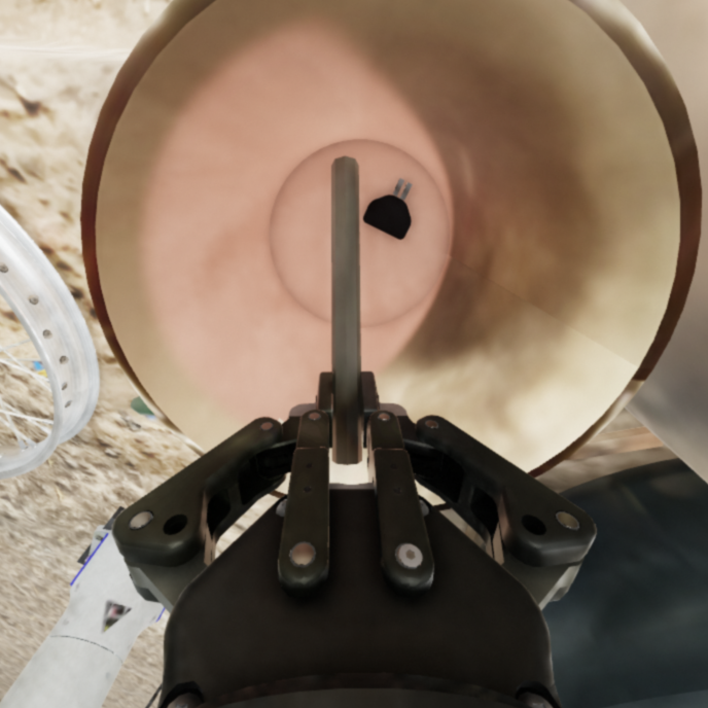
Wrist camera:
<question>What's the depth of the dark metal bar at (348, 417) in this frame, in cm? No need to be exact.</question>
<answer>16</answer>
<question>What's the depth of the silver spoked motorcycle wheel at (9, 273) in this frame, in cm? No need to be exact.</question>
<answer>28</answer>
<question>What's the depth of point (499, 177) in this frame, in cm? No need to be exact.</question>
<answer>16</answer>
<question>What's the depth of point (423, 112) in this frame, in cm? No need to be exact.</question>
<answer>16</answer>
<question>What's the depth of the black rounded block at (384, 212) in this frame, in cm? No need to be exact.</question>
<answer>26</answer>
<question>What's the depth of point (542, 415) in this frame, in cm? No need to be exact.</question>
<answer>15</answer>
<question>Tell me which of point (391, 550) and point (677, 292) is more distant from the lens.</question>
<answer>point (677, 292)</answer>
